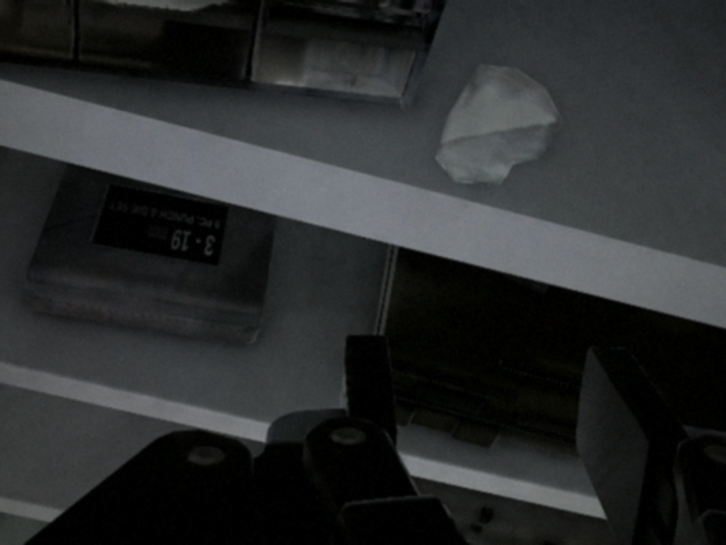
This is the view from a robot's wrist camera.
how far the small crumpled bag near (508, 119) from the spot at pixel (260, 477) 0.326 meters
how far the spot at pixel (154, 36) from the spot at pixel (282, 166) 0.073 meters
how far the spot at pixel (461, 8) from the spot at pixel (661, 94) 0.114 meters
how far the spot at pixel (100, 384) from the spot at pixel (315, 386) 0.138 meters
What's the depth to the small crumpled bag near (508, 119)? 0.421 meters
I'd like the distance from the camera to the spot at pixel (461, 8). 0.478 meters
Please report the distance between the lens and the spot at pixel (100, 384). 0.573 meters
